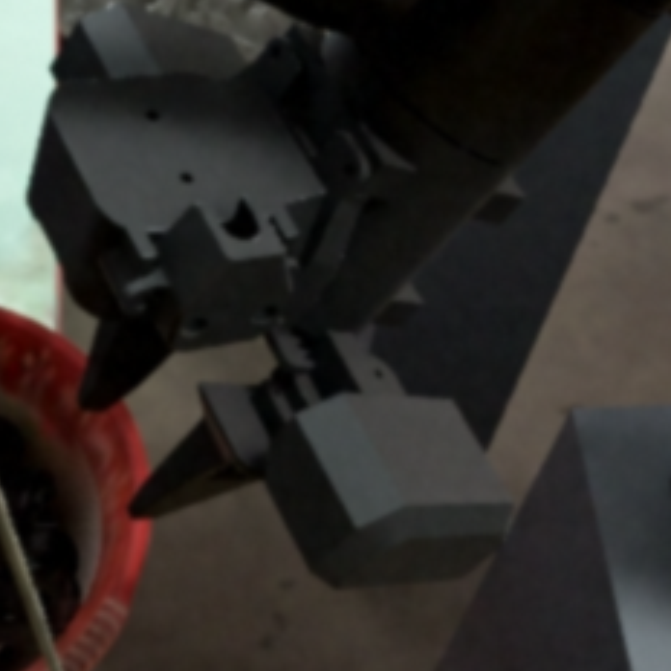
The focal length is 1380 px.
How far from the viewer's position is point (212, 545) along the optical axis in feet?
4.716

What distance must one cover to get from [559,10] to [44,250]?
41.0 centimetres

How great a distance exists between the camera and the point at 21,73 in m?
0.736

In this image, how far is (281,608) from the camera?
1.406 metres

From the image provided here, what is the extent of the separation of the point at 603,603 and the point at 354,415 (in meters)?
0.327

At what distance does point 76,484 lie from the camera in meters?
0.557

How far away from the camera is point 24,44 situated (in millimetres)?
748

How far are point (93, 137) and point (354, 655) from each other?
1138 mm

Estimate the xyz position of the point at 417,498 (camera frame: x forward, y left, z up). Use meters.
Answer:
(0.324, -0.019, -0.038)

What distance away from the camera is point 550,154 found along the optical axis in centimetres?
97.4

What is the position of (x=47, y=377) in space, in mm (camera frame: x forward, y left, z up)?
(542, 114, -16)

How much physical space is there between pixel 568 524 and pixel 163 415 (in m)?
0.908

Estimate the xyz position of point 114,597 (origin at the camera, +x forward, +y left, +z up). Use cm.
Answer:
(48.0, 7.8, -9.3)

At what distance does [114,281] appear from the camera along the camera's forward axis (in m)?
0.303

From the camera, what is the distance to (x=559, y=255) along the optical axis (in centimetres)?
107.2

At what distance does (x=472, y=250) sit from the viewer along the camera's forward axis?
1.052 m
